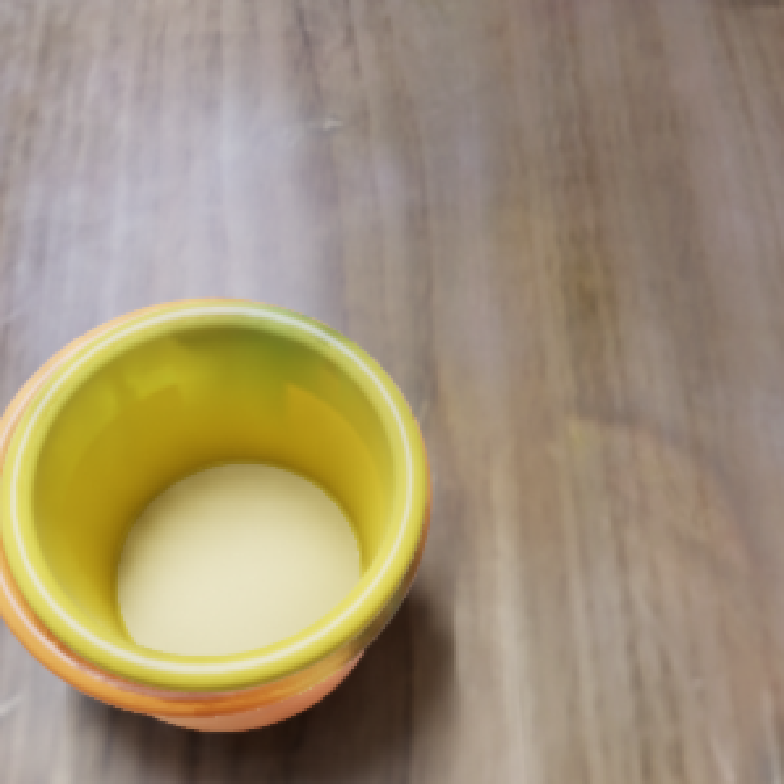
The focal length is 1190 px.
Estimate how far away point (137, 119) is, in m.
0.238
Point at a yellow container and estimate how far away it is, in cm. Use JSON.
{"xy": [200, 457], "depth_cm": 19.3}
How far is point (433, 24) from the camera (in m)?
0.249
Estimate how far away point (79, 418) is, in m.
0.166
